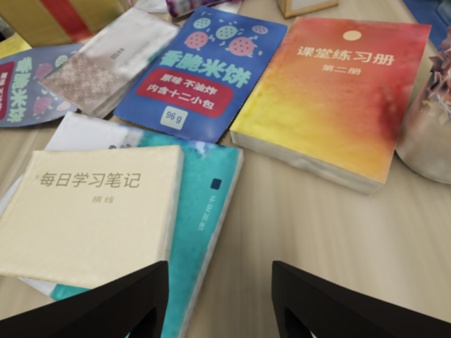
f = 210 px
### lateral/vertical alignment correction for the blue rectangular packet at x=202, y=108
Give it in centimeters. A rough figure will do. Number only. Positive means right and down.
[-2, -9]

### Can you tell me how I should move the hand, sideways, vertically and forward or back, to get to the orange book at x=308, y=119? Give it in centimeters. A rough figure will do. Number only. Positive means right and down and forward.
[+9, -7, +15]

### Measured only along the gripper's pointing direction, how far away from the fingertips is the blue rectangular packet at x=202, y=108? Give it in centimeters. A rough figure will do. Number only.
19

### Would the hand remain short of point x=72, y=92 following a 10 cm forward move along its axis? (Y/N)
Y.

### distance from fingertips to point x=303, y=51? Give it in centimeters. A rough figure will do. Number only.
29

### in the cam frame, jaws up or down toward point x=72, y=92
up

### Please say if point x=116, y=262 is on the left or right of the tool.
left

### fingertips to point x=116, y=262, forward component along the approach axis only? Give it in centimeters. A rough figure will do. Number only.
10

